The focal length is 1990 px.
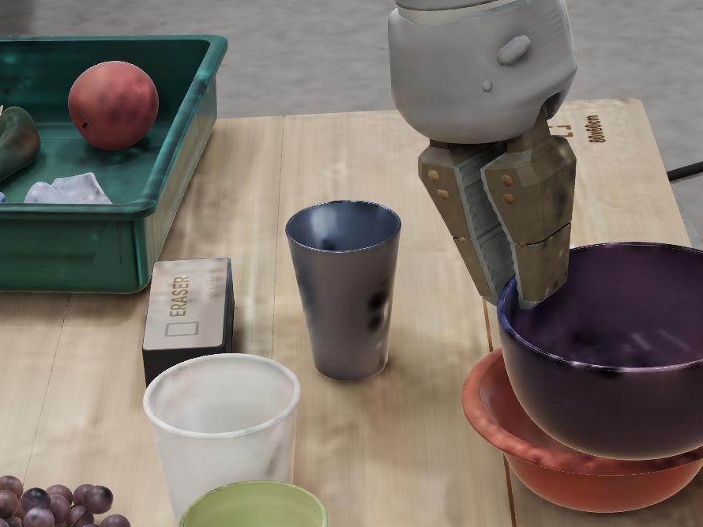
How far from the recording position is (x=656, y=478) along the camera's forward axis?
1.129 metres

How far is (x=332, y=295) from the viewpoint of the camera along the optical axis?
4.164 ft

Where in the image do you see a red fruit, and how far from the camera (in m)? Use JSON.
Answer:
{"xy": [123, 108], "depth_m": 1.608}

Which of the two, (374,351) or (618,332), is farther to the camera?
(374,351)

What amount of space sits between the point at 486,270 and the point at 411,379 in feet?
0.807

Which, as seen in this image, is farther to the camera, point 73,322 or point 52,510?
point 73,322

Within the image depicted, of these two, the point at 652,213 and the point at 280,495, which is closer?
the point at 280,495

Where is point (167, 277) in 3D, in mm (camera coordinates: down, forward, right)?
(10, 1370, -127)

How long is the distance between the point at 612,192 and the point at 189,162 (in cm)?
33.0

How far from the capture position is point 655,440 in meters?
1.005

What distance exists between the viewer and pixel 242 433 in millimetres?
1055

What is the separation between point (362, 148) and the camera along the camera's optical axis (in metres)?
1.636

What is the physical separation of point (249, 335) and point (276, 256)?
0.387 ft

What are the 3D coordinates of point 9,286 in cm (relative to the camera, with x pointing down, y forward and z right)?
(1.6, 142.9, -24.6)

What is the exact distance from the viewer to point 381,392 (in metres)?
1.296

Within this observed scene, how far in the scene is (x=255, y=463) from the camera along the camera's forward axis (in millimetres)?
1071

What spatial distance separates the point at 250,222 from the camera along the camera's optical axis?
152.6cm

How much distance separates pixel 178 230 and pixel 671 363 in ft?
1.714

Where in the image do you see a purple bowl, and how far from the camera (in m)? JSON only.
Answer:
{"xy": [644, 340], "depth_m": 1.116}
